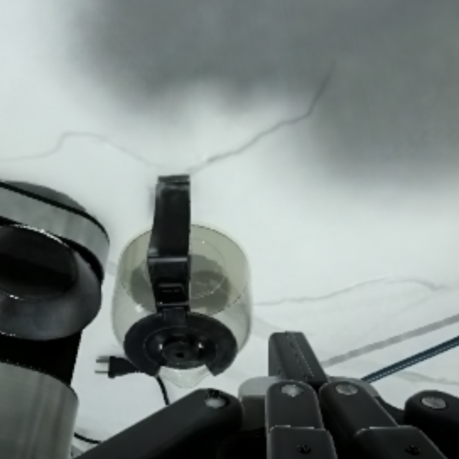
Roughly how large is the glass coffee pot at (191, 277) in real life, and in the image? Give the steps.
True span ≈ 14.1 cm
Edge pixels: (145, 373), (220, 227)
Apparent span = √((220 − 145)² + (373 − 227)²) = 164 px
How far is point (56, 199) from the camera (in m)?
0.45
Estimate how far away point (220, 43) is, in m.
0.35
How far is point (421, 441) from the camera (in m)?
0.10
